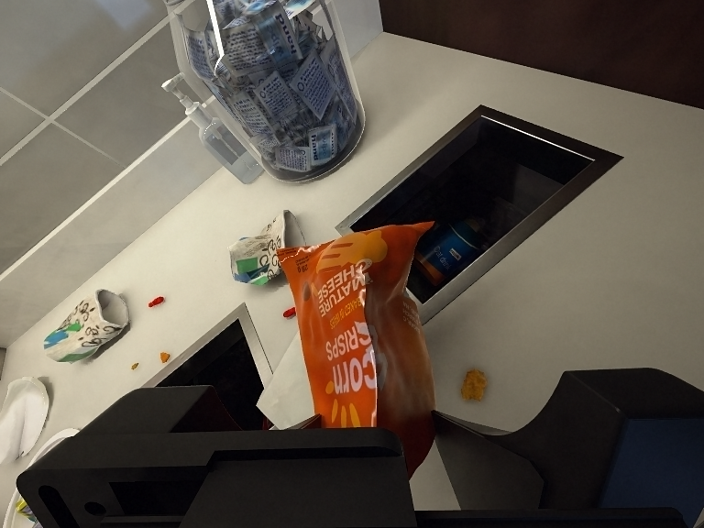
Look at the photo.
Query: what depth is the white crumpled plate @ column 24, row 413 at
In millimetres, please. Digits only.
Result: 402
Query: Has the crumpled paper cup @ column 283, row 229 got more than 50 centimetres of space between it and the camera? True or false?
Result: False
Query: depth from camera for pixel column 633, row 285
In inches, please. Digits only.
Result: 7.9
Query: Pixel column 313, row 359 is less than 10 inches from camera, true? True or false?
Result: True
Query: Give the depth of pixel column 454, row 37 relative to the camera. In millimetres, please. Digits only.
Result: 390
